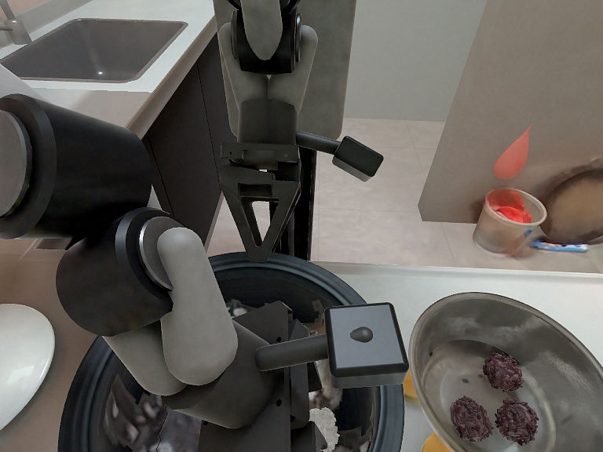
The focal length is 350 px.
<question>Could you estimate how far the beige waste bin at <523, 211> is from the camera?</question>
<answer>That's 1556 mm.</answer>
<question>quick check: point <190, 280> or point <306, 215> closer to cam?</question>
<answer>Point <190, 280> sits closer.</answer>
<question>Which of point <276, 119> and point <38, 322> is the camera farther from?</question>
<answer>Point <38, 322> is further away.</answer>
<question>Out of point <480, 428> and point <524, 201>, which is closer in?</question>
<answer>Should be point <480, 428>.</answer>
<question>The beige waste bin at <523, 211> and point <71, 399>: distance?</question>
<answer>Somewhere around 1756 mm.</answer>
